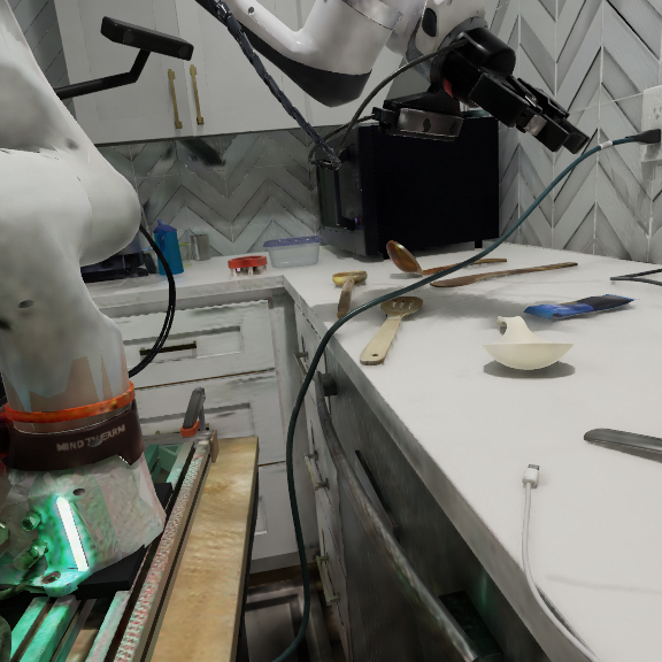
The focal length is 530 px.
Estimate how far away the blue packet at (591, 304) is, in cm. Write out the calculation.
True span ~ 13.5 cm
Edge pixels: (531, 314), (634, 298)
Apparent span = sqrt((634 - 531)**2 + (314 - 298)**2) = 104 px
Distance = focal length * true span / apparent span = 530 * 13.5 / 104 = 68.8 cm
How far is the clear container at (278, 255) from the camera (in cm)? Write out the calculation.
True span ~ 12.8 cm
Edge pixels: (270, 258), (318, 253)
Apparent span = sqrt((318 - 270)**2 + (258 - 253)**2) = 48 px
Distance = focal length * true span / apparent span = 530 * 12.8 / 48 = 141.3 cm
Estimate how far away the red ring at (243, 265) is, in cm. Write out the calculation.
True span ~ 9.7 cm
Edge pixels: (228, 267), (267, 263)
Apparent span = sqrt((267 - 228)**2 + (267 - 263)**2) = 39 px
Distance = focal length * true span / apparent span = 530 * 9.7 / 39 = 131.8 cm
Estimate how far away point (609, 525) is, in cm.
27.1
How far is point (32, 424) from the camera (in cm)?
47.9
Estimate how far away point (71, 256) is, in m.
0.451
